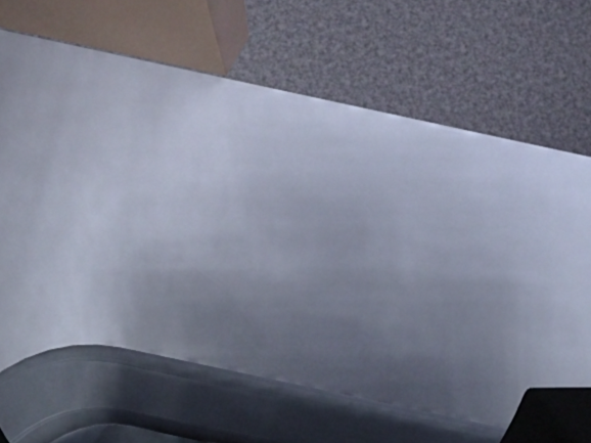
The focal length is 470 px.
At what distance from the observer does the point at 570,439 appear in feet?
0.144

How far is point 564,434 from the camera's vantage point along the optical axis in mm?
44

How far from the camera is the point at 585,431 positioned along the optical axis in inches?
1.75

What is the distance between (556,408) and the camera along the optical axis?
0.047 m

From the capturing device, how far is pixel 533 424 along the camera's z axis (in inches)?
1.95
